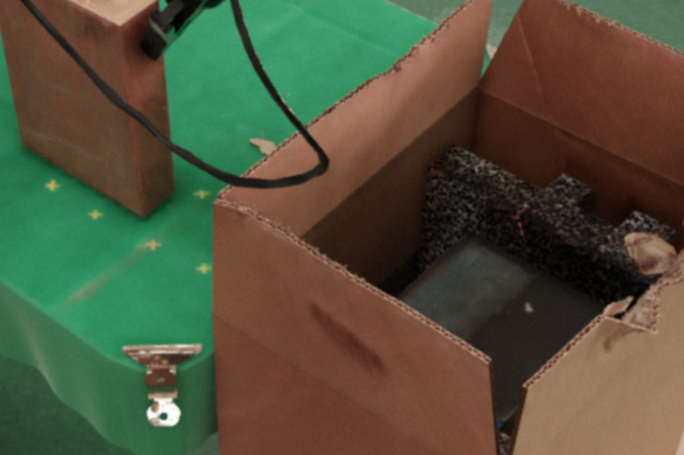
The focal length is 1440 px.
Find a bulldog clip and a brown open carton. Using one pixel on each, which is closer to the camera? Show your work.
Bulldog clip: pixel (160, 378), depth ≈ 130.3 cm
Brown open carton: pixel (359, 386), depth ≈ 118.4 cm
Compare the depths: 118.4 < 130.3
Answer: brown open carton
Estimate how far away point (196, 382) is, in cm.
134.3
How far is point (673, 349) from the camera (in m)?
1.33
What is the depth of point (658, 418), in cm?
142.3
